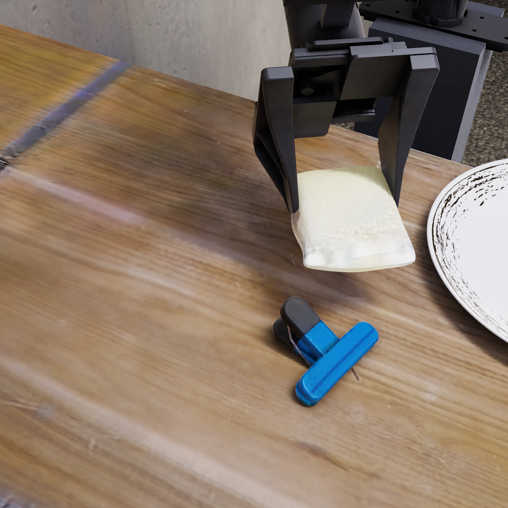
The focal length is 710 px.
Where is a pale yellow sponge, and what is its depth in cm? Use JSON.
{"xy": [330, 222], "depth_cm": 51.4}
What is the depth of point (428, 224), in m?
0.593
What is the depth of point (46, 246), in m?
0.588
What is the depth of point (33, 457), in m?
0.450
